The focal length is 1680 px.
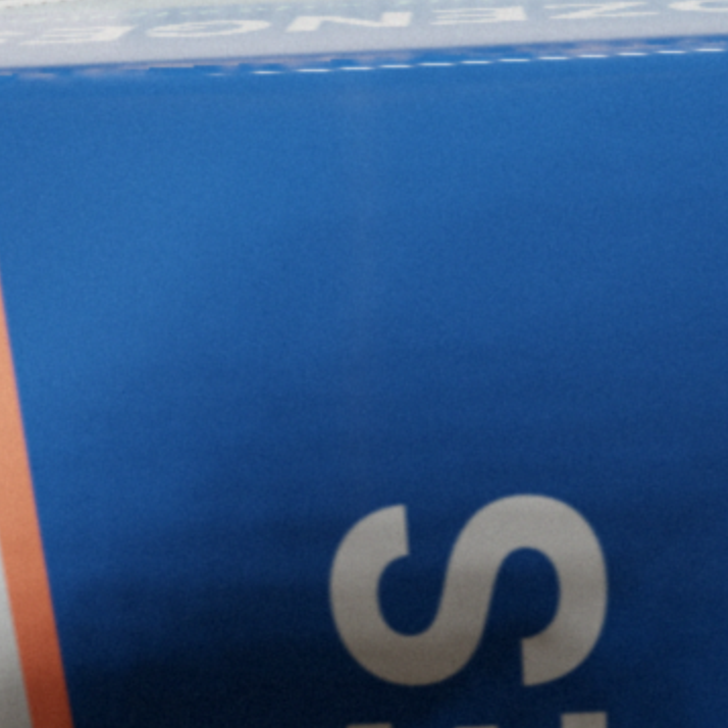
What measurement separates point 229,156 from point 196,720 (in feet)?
0.07

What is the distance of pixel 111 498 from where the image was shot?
65 mm

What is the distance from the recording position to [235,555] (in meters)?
0.07

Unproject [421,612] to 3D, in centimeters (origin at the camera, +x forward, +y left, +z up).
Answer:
(6.6, -0.2, -1.0)

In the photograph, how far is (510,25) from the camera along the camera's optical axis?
6.5 cm

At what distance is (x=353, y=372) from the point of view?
6.3cm

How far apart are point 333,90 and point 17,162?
12 mm

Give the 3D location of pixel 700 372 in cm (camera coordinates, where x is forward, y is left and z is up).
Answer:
(6.3, -1.3, 0.0)

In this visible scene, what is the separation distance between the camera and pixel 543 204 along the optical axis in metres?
0.06

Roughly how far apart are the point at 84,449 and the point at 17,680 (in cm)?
1.0

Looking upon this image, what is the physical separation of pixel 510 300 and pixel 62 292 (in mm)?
16

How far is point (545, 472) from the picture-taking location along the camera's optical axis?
0.210 feet

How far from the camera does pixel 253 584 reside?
0.216ft

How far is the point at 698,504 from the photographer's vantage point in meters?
0.06

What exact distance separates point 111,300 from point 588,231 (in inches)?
0.69

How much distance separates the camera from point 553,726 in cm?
6.7

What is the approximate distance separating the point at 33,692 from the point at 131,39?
26 mm

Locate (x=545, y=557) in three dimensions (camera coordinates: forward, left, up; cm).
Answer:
(6.5, -0.7, -0.8)
